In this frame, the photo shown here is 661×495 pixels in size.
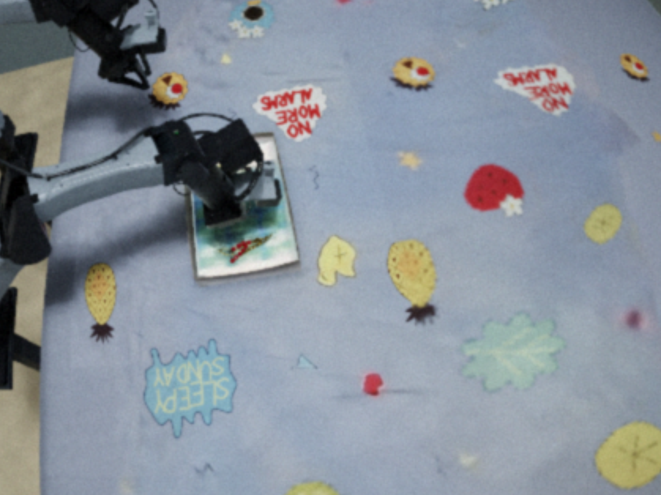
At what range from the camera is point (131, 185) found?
613mm

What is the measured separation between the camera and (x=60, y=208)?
22.35 inches

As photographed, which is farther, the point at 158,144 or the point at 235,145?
the point at 235,145

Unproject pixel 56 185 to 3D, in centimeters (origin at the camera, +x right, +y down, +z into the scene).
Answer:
(-34.5, -7.4, 54.6)

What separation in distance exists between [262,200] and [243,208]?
3.6 cm

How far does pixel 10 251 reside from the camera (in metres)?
0.553

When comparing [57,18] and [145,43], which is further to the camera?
[145,43]

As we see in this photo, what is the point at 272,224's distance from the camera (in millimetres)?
899

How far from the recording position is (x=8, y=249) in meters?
0.557

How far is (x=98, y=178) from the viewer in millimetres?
571

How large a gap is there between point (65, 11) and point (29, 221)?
34.5cm

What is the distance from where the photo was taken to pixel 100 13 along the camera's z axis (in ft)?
2.133

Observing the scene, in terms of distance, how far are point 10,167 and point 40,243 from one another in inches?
4.36

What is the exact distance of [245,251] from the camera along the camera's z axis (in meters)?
0.867

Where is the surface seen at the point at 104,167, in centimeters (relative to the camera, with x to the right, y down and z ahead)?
(-28.9, -10.0, 57.6)

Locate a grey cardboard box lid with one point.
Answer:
(221,279)

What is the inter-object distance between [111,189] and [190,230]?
270 mm
